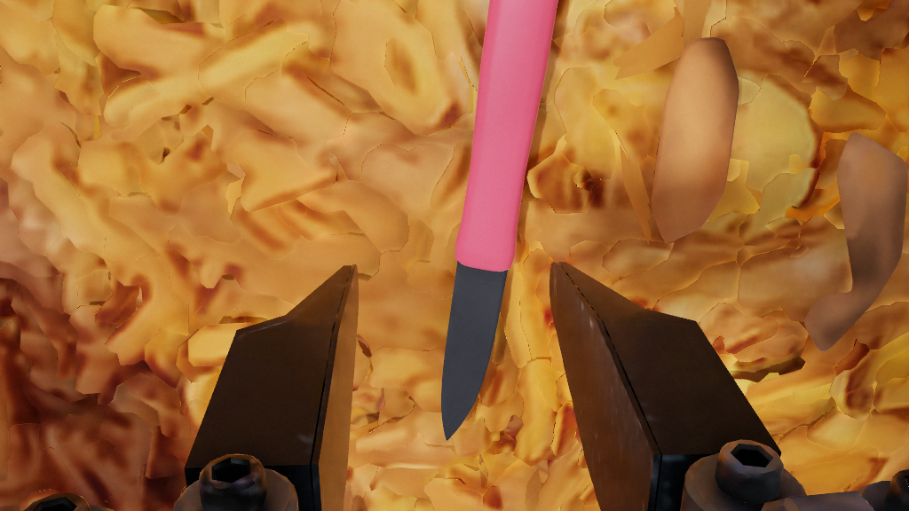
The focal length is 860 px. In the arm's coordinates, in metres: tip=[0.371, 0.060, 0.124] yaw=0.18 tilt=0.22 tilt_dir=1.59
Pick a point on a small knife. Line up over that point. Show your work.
Small knife: pixel (485, 215)
Spot straight below the gripper: (418, 184)
Error right in the picture ≈ 0.019 m
Error up in the picture ≈ -0.008 m
Picture right, in the arm's axes = (cos(yaw), sin(yaw)) = (cos(0.18), sin(0.18)) = (0.984, 0.179)
Picture up, in the arm's axes = (-sin(yaw), cos(yaw)) = (-0.179, 0.984)
Move = error right · picture right + error up · picture up = 0.019 · (0.984, 0.179) + (-0.008) · (-0.179, 0.984) = (0.020, -0.004) m
Goal = tip + move = (0.371, 0.060) + (0.020, -0.004) = (0.391, 0.056) m
Distance to move = √(0.020² + (-0.004)²) = 0.02040 m
Already lined up (within 0.02 m)? 0.02040 ≥ 0.02, so no
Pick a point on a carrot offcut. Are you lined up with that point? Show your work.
Carrot offcut: pixel (870, 164)
Spot straight below the gripper: (418, 184)
Error right in the picture ≈ 0.125 m
Error up in the picture ≈ 0.008 m
Picture right, in the arm's axes = (cos(yaw), sin(yaw)) = (cos(0.18), sin(0.18)) = (0.984, 0.179)
Picture up, in the arm's axes = (-sin(yaw), cos(yaw)) = (-0.179, 0.984)
Move = error right · picture right + error up · picture up = 0.125 · (0.984, 0.179) + 0.008 · (-0.179, 0.984) = (0.122, 0.030) m
Goal = tip + move = (0.371, 0.060) + (0.122, 0.030) = (0.493, 0.090) m
Distance to move = √(0.122² + 0.030²) = 0.126 m
Lined up (within 0.02 m)? 0.126 ≥ 0.02, so no
